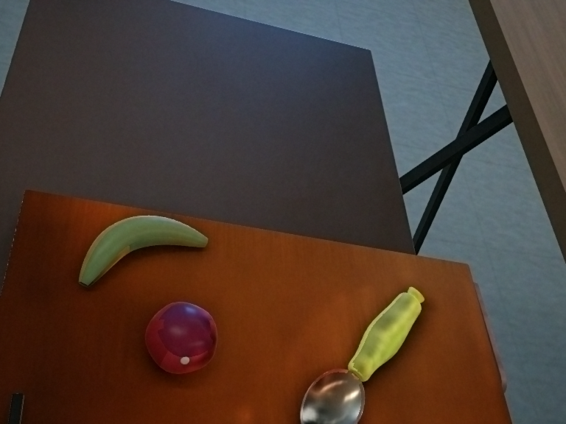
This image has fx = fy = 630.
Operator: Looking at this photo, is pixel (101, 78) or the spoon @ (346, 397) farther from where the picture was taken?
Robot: pixel (101, 78)
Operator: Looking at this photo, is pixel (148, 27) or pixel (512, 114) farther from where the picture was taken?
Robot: pixel (148, 27)
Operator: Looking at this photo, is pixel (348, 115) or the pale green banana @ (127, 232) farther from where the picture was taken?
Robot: pixel (348, 115)
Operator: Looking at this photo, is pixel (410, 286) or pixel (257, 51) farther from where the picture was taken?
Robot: pixel (257, 51)
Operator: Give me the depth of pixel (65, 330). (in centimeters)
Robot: 38.3
